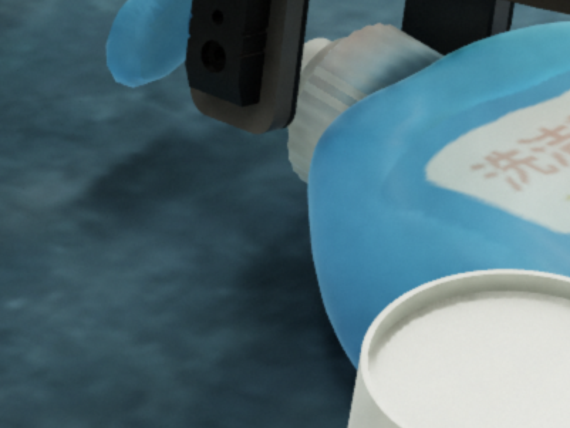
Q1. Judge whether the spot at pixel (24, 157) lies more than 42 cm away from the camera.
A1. Yes.

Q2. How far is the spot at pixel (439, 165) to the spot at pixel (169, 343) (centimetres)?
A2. Approx. 8.1 cm.

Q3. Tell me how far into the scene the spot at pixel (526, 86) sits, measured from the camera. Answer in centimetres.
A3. Approx. 79.9 cm.

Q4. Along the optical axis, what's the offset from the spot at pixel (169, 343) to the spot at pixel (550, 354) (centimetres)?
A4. Approx. -12.6 cm.

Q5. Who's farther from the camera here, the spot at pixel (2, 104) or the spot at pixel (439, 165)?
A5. The spot at pixel (2, 104).

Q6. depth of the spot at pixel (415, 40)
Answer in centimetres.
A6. Approx. 83.8 cm.

